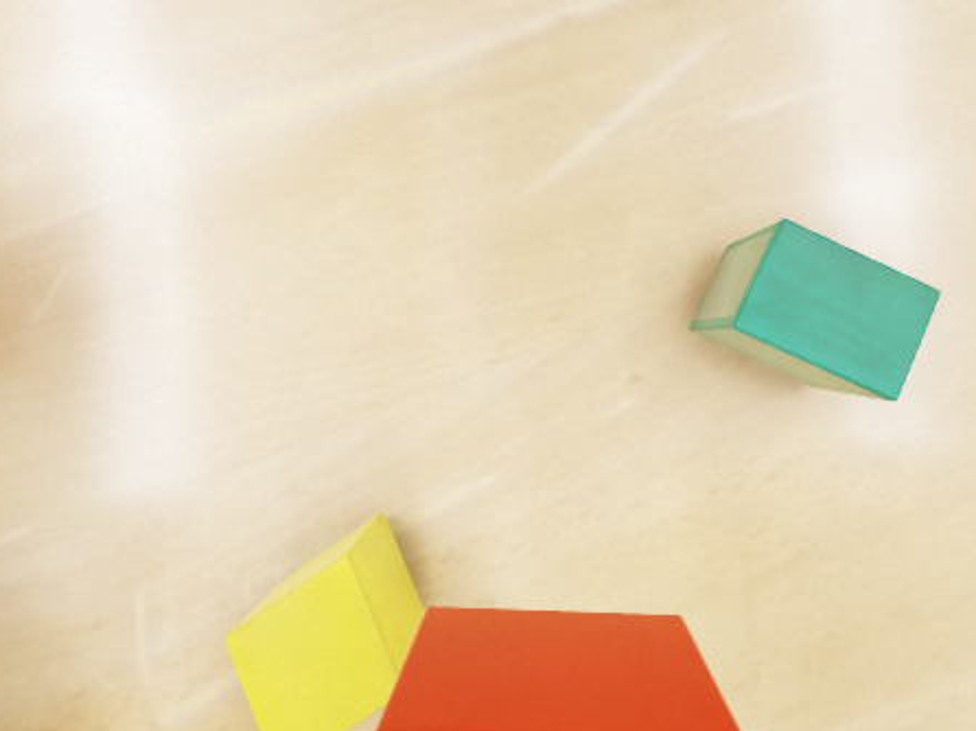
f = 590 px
Please work out how wide the green block @ (x=767, y=287) is.
A) 9.4 centimeters
B) 5.1 centimeters
C) 32.6 centimeters
D) 17.5 centimeters
-> B
How far away does the yellow block @ (x=359, y=648) sit from the point where this was shot?
A) 26.0 centimeters
B) 13.2 centimeters
C) 9.4 centimeters
D) 18.5 centimeters
-> B
From this vantage point, how far off is the green block @ (x=767, y=287)?
A) 13.0 centimeters
B) 26.3 centimeters
-> A
